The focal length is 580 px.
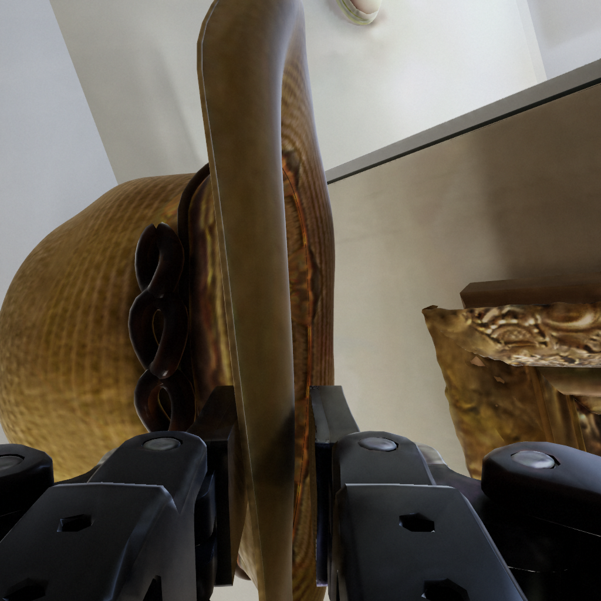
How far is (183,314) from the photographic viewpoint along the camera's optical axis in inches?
6.40

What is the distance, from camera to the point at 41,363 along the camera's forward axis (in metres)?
0.18

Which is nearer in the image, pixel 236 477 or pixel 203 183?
pixel 236 477

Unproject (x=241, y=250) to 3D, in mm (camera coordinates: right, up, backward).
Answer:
(-11, 9, -104)

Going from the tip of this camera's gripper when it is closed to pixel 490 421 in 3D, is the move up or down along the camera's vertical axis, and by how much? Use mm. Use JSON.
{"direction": "down", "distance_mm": 30}

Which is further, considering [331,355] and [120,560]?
[331,355]

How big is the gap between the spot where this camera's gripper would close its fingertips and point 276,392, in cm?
2.0

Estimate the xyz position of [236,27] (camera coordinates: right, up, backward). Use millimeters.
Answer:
(-15, 63, -136)

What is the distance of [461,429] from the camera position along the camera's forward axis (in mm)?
294

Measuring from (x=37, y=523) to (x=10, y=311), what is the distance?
6.74 inches

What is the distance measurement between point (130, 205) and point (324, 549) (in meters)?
0.15

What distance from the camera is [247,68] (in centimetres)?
12.8

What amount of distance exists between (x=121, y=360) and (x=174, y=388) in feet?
0.08

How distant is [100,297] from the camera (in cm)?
17.8

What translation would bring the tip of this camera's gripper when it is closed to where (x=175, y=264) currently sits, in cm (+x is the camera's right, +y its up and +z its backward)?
(-3.1, 3.8, -4.3)

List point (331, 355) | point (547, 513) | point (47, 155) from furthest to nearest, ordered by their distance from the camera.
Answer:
point (47, 155), point (331, 355), point (547, 513)

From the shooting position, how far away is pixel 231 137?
11.4 cm

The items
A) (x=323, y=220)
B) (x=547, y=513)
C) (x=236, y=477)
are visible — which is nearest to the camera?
(x=547, y=513)

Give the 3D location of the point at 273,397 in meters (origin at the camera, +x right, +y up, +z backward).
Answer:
(-0.005, -0.017, -0.103)

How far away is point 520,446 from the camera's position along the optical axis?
7.4cm

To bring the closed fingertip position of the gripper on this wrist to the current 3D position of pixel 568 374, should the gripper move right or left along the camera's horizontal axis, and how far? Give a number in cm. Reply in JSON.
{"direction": "right", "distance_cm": 12.7}

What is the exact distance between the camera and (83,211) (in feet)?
0.75

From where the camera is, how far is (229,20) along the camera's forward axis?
13.7 centimetres

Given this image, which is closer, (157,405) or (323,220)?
(157,405)

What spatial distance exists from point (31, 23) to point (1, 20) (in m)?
0.05

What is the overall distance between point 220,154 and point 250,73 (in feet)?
0.09

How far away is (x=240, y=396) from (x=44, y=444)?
0.13 meters
